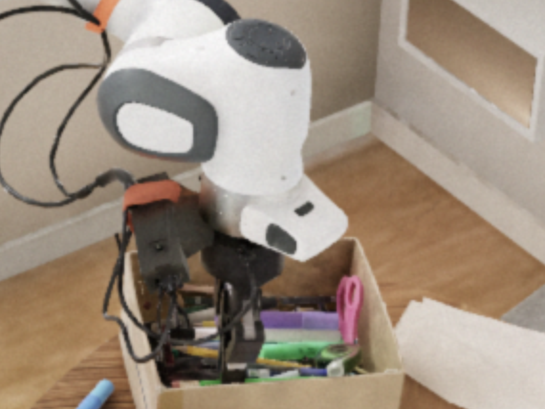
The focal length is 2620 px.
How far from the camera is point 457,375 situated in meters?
2.53

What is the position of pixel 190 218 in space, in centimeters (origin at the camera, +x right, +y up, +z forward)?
(-7.1, -1.2, 227.6)

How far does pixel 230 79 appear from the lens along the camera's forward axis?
2182 millimetres

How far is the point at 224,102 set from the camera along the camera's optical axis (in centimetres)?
219.3

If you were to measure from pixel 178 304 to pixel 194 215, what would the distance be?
0.664ft

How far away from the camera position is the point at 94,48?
158.85 inches

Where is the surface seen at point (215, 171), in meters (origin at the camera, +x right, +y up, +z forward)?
(-0.049, 0.029, 2.238)

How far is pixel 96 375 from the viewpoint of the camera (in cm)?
249.6

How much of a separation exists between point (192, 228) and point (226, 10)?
0.645 ft

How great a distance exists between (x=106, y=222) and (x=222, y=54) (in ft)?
6.75

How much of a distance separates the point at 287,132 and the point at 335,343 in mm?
350

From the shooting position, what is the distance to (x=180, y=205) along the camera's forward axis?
2.29 meters

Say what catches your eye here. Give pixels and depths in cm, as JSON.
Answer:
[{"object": "green highlighter", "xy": [295, 350], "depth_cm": 247.0}, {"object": "flat paper", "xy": [440, 343], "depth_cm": 257.0}, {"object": "pink scissors", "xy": [348, 320], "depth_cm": 249.6}]

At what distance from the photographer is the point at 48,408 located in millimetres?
2454

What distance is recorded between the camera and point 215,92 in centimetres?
219.3
